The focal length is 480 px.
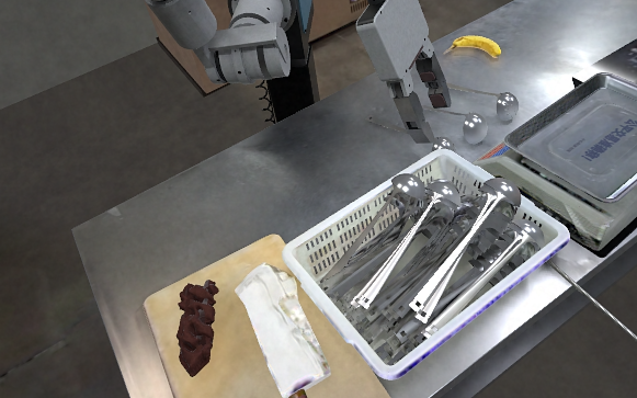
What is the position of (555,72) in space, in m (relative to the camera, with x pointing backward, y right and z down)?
(-1.329, 0.651, -0.347)

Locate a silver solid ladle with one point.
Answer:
(414, 189)

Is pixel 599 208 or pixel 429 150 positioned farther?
pixel 429 150

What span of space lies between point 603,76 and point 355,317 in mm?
773

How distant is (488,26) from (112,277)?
1308 millimetres

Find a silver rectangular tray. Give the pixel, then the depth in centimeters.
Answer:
(609,118), 100.4 centimeters

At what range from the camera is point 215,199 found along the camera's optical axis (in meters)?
1.17

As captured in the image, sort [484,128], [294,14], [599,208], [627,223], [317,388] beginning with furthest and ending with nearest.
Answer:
[294,14] → [484,128] → [627,223] → [599,208] → [317,388]

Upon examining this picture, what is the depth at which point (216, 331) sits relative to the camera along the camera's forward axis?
0.91 m

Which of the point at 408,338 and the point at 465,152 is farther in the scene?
the point at 465,152

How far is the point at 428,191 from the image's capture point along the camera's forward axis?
90.1cm

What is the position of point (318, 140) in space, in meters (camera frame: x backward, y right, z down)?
(-1.266, 0.000, -0.153)

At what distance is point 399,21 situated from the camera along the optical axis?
0.84 meters

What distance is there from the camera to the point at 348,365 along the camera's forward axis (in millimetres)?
832

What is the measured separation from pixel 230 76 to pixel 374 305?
0.58 meters

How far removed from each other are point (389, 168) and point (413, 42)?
0.35 m

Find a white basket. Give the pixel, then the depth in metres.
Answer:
[442,166], 1.029 metres

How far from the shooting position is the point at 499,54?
138.7cm

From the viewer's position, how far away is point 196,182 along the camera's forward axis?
121.9cm

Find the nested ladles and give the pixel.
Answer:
(409, 280)

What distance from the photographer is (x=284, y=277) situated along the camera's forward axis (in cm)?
95.8
